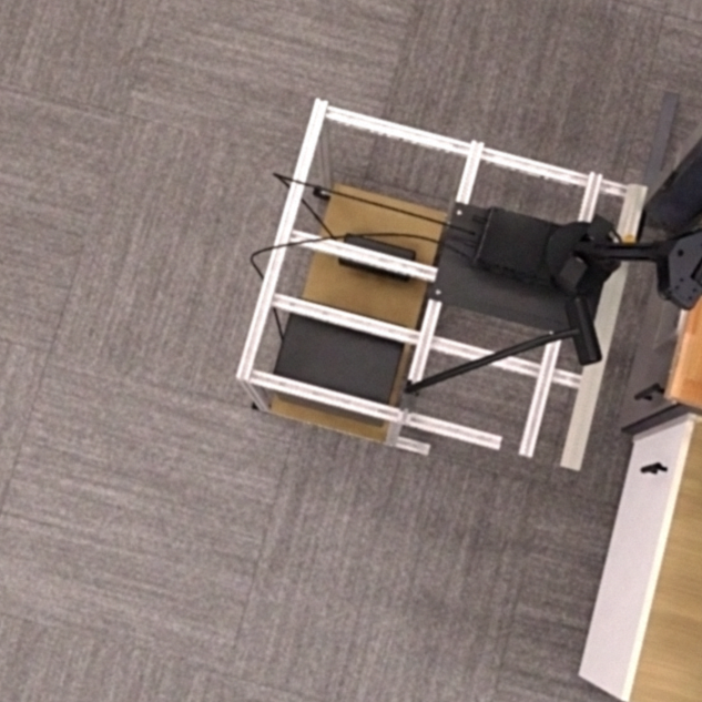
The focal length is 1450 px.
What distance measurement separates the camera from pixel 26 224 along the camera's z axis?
288.4 centimetres

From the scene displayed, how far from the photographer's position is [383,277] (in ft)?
9.105

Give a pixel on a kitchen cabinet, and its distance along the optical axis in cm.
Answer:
[617,587], 257.0 cm

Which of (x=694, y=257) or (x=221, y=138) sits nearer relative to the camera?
(x=694, y=257)

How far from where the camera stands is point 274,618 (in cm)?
277.8

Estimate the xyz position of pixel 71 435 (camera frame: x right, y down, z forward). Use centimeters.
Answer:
(-54.0, 16.3, 282.7)

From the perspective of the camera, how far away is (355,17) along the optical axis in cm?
293.8

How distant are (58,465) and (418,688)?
811 millimetres

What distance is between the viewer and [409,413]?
221.5cm

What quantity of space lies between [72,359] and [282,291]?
0.429m

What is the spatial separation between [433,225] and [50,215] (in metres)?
0.759

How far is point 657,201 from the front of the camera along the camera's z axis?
9.008 feet

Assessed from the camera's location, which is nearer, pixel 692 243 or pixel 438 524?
pixel 692 243

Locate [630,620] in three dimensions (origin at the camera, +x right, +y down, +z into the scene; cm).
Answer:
(45.8, 44.2, 237.3)

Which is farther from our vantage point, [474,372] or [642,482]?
[474,372]

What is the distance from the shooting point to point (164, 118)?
114.62 inches

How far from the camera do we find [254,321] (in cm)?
224.5

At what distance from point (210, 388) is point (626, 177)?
929 millimetres
